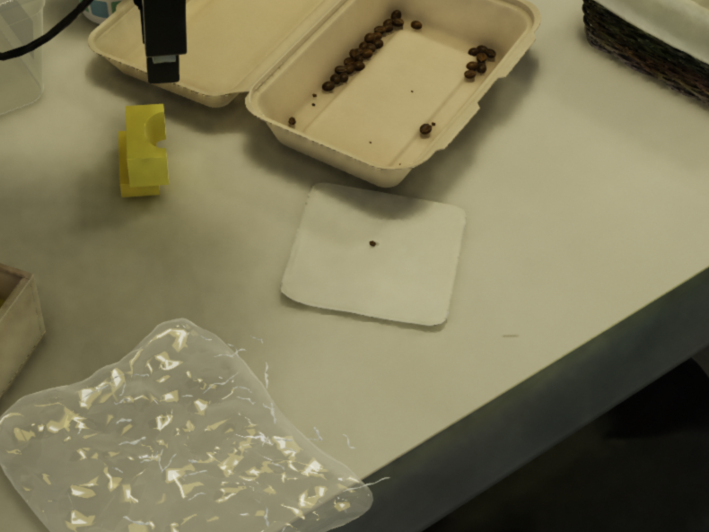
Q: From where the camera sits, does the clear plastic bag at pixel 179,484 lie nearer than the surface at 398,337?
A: Yes.
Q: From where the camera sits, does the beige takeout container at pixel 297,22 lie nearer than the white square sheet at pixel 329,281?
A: No.
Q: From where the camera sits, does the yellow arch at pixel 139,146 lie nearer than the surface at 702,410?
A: Yes.
